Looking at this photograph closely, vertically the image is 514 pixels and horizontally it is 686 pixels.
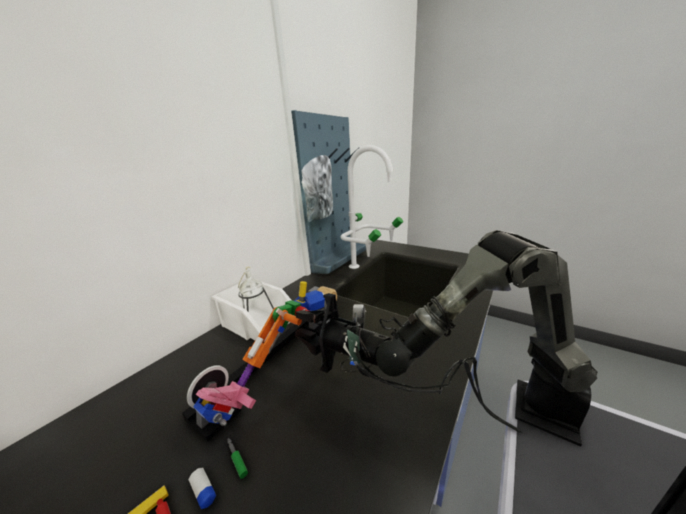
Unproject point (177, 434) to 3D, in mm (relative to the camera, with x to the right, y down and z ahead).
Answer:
(-343, 368, 532)

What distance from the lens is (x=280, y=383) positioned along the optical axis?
0.639 metres

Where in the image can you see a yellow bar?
(161, 493)

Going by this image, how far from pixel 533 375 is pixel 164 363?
0.921 meters

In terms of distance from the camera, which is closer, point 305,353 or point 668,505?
point 668,505

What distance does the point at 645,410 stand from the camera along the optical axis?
4.216 ft

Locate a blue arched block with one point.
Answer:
(207, 405)

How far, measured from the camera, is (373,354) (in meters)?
0.454

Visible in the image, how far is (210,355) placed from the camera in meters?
0.742

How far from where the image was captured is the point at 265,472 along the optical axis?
1.509 feet

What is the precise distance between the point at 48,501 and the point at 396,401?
642 millimetres

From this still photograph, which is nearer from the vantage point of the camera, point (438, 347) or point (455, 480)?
point (438, 347)

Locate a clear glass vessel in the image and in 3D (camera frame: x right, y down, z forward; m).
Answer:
(252, 284), at (-0.281, 0.086, 0.797)

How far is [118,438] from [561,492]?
82.9 cm

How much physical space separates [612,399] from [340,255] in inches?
63.44

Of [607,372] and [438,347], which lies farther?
[607,372]

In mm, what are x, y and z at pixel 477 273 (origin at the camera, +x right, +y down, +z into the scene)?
(204, 25, 391)

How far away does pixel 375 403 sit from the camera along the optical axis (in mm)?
574

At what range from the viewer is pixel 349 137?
4.150ft

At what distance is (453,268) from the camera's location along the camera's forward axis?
123.5cm
